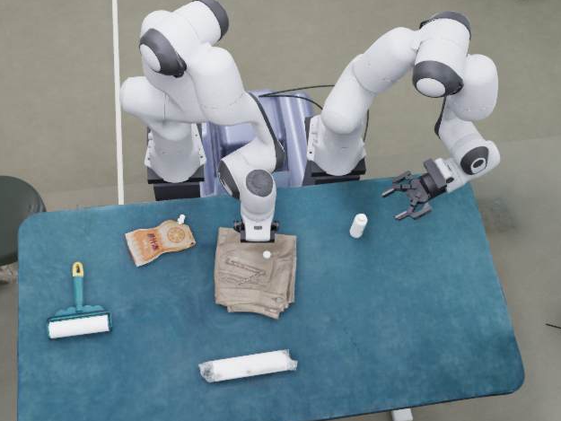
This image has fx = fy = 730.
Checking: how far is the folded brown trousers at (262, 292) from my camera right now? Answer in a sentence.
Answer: The depth of the folded brown trousers at (262, 292) is 206 cm.
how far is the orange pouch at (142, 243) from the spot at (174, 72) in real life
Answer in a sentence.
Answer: The real-world distance between the spot at (174, 72) and the orange pouch at (142, 243) is approximately 67 cm.
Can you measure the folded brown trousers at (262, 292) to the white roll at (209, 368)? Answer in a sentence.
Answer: In the real scene, the folded brown trousers at (262, 292) and the white roll at (209, 368) are separated by 26 cm, point to point.
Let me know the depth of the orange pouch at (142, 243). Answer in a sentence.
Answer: The z-distance from the camera to the orange pouch at (142, 243) is 210 cm.
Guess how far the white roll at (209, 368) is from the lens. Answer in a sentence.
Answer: From the lens, the white roll at (209, 368) is about 195 cm away.
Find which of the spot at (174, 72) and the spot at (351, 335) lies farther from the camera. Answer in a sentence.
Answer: Checking the spot at (174, 72) against the spot at (351, 335), the farther from the camera turns out to be the spot at (351, 335).
